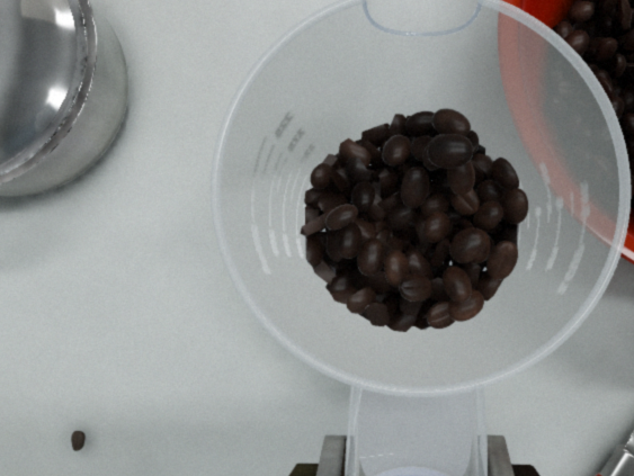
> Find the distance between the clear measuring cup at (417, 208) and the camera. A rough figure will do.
17 centimeters
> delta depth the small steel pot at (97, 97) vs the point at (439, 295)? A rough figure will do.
5 centimeters
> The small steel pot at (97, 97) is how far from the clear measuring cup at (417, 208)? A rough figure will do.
12 centimeters
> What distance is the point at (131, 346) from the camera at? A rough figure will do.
23 centimeters
